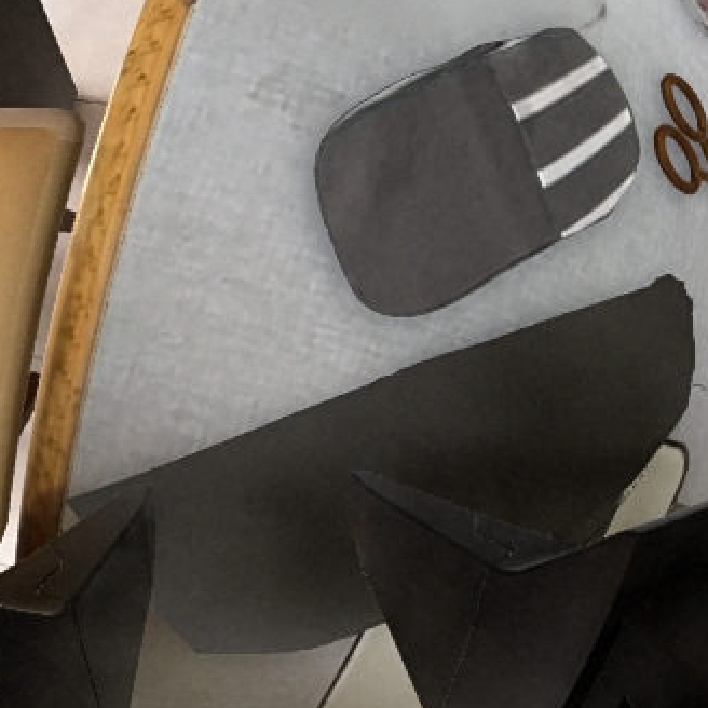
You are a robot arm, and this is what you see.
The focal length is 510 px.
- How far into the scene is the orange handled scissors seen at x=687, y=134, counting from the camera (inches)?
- 8 inches
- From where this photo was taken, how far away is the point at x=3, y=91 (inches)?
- 15 inches
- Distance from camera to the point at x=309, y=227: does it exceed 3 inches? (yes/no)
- Yes
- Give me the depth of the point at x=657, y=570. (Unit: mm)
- 44 millimeters
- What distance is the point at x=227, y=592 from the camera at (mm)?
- 149 millimeters
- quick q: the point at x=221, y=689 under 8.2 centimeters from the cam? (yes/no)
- No
